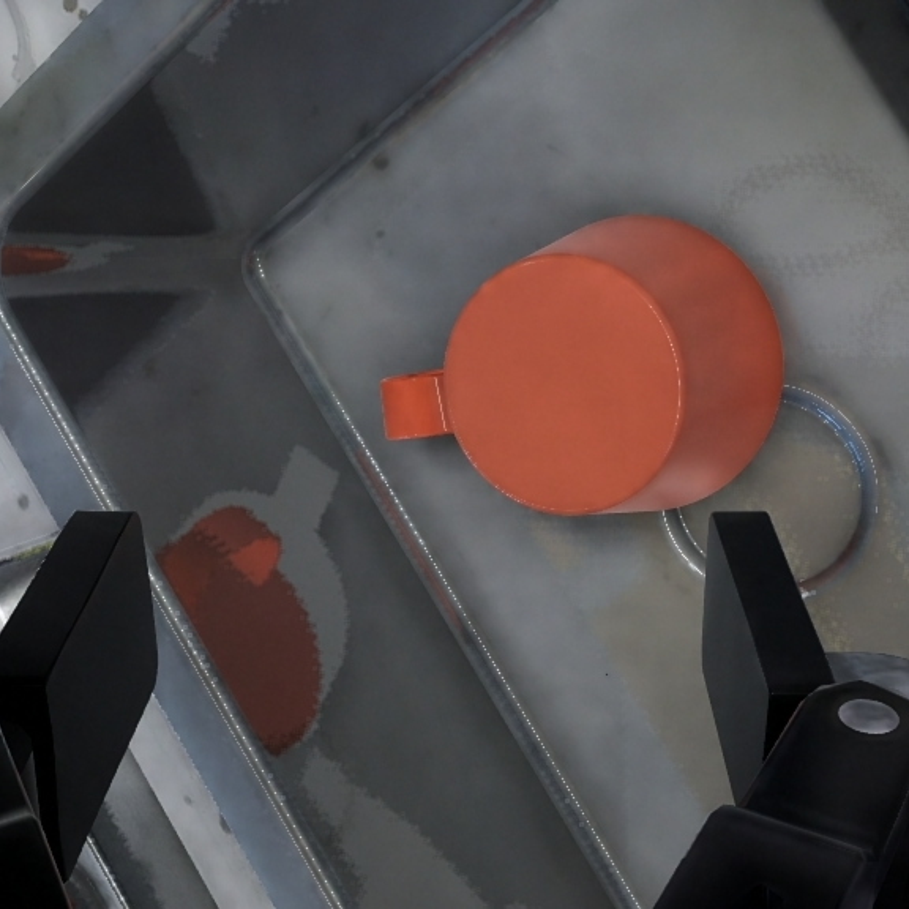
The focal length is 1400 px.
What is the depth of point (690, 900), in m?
0.091
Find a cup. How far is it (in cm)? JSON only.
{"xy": [682, 379], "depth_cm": 22.9}
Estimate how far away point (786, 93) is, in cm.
25.5
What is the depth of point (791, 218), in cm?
25.8
